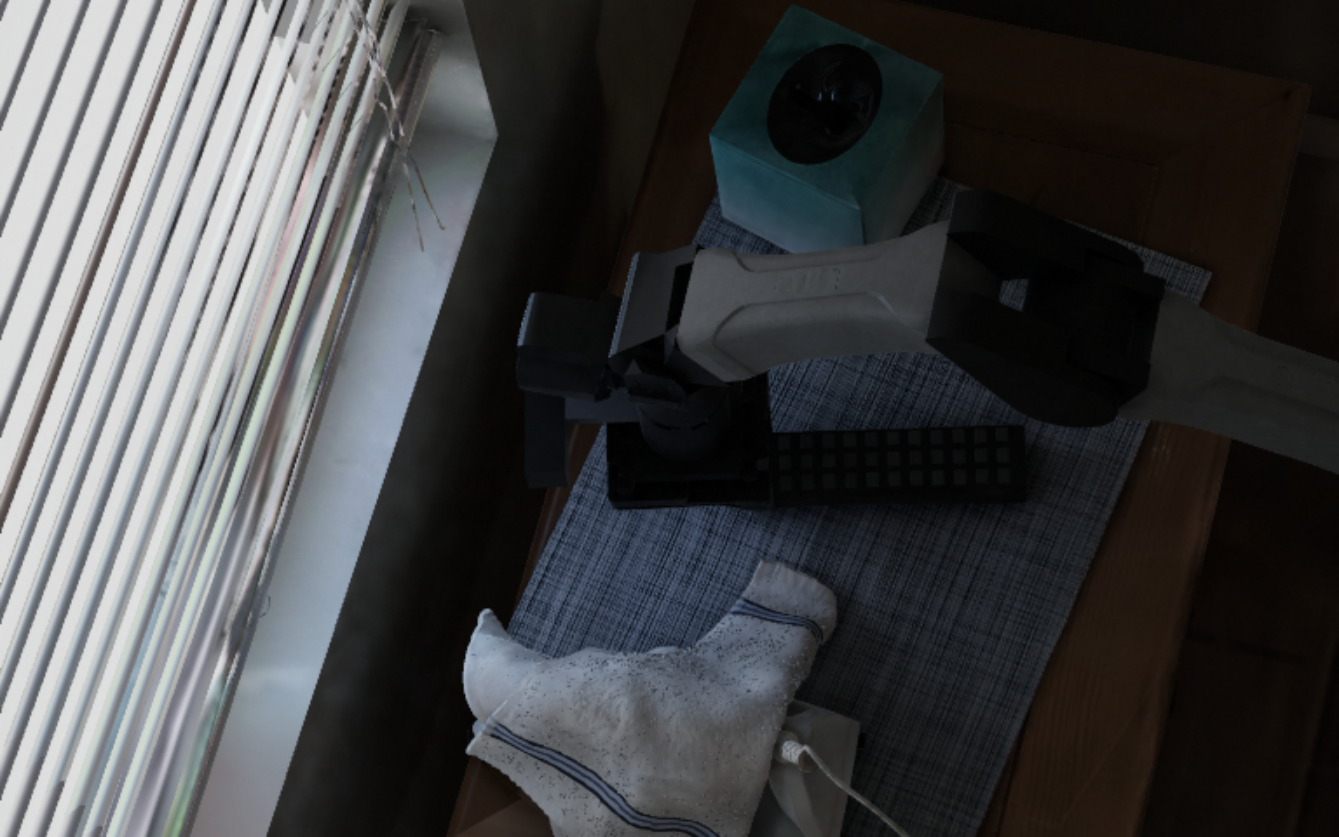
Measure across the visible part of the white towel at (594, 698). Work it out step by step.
Physical size: about 19.9 cm
Endpoints: (465, 698), (793, 698)
Apparent size = 793 - 465 = 328 px
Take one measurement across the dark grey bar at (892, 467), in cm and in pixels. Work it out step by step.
Physical size: about 4.8 cm
Endpoints: (891, 429), (893, 503)
Apparent size = sqrt((893 - 891)^2 + (503 - 429)^2) = 74 px
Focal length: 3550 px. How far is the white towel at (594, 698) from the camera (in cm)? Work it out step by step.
Depth = focal length * physical size / apparent size = 3550 * 19.9 / 328 = 215.4 cm
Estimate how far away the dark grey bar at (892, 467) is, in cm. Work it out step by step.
Depth = focal length * physical size / apparent size = 3550 * 4.8 / 74 = 230.3 cm
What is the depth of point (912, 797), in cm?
223.2
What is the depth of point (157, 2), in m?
1.695
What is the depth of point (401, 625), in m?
2.359
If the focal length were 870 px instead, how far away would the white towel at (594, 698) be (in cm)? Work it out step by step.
Depth = focal length * physical size / apparent size = 870 * 19.9 / 328 = 52.8 cm
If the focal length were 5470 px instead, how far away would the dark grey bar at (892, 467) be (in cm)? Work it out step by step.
Depth = focal length * physical size / apparent size = 5470 * 4.8 / 74 = 354.8 cm
